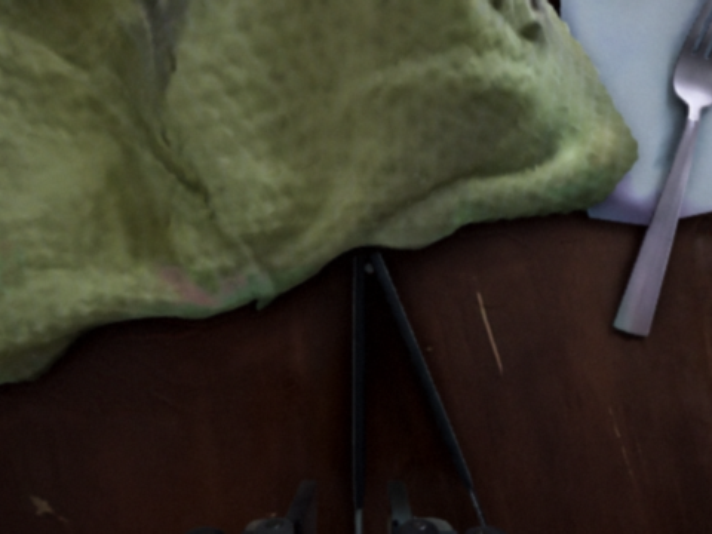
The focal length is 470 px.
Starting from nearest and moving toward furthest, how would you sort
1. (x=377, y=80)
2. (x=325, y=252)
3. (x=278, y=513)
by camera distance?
(x=377, y=80)
(x=325, y=252)
(x=278, y=513)

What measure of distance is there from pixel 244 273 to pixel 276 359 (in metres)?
0.05

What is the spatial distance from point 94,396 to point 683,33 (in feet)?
1.25

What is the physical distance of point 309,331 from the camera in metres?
0.26

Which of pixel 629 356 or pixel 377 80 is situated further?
pixel 629 356

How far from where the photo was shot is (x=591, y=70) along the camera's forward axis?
0.816 feet

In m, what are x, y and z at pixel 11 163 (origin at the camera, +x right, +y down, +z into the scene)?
(-0.162, -0.049, 0.230)

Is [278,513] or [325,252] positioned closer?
[325,252]

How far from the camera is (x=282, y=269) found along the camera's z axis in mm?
244

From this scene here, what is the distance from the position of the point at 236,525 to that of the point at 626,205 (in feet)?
0.89

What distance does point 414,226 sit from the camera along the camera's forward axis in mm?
235

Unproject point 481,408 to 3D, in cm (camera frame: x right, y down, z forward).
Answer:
(6.8, 7.7, 25.3)

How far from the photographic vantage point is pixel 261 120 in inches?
8.47

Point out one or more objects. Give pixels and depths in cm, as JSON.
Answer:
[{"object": "fork", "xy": [648, 267], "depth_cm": 24.7}]

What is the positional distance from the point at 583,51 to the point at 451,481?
0.789 ft

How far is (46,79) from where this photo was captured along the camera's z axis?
0.25 metres

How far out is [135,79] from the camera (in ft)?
0.78

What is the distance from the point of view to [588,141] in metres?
0.24
